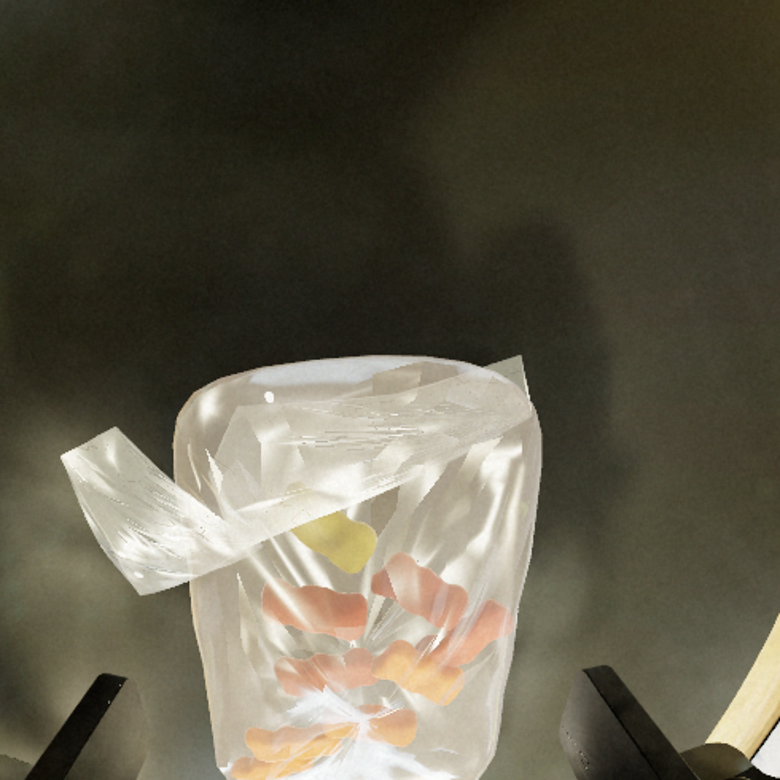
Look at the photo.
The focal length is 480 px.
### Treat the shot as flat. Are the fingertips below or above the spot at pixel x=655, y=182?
Below

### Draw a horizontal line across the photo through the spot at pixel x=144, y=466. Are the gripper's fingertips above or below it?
Below

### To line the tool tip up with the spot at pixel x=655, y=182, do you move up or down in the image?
Up

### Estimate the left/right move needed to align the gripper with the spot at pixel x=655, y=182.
Right by 8.5 cm

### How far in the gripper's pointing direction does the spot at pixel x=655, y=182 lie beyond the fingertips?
Around 2.9 cm

